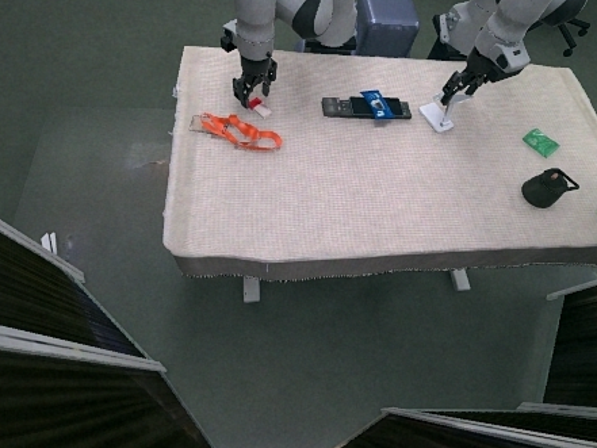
- Could you estimate how far the spot at pixel (509, 71) is from the camera? (in centimetres)
= 74.6
- Tell me the distance from the camera to the blue snack packet at (370, 95). (in centimetres)
= 99.0
- So how far away from us is the green packet at (542, 142) in this picture? (in centimetres)
= 102.1
- Can you estimate how far the spot at pixel (145, 412) is from the green packet at (542, 142)? (in centimetres)
= 136.0
- Range to the dark grey folded stand at (335, 108)? (in centimetres)
= 96.5
- dist the dark grey folded stand at (335, 108) to the white phone holder at (432, 114)? (in centimetres)
= 31.3
